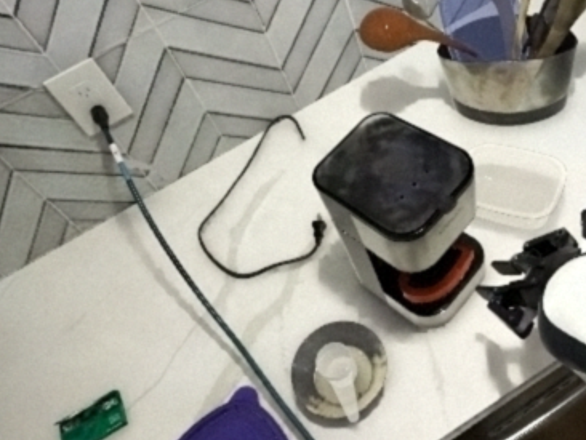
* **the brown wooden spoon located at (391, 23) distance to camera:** 0.917 meters.
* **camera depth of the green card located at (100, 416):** 0.973 meters.
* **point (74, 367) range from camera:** 1.048 meters.
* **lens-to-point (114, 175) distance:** 1.135 meters.
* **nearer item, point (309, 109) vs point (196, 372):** Point (196, 372).
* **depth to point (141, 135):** 1.099 meters.
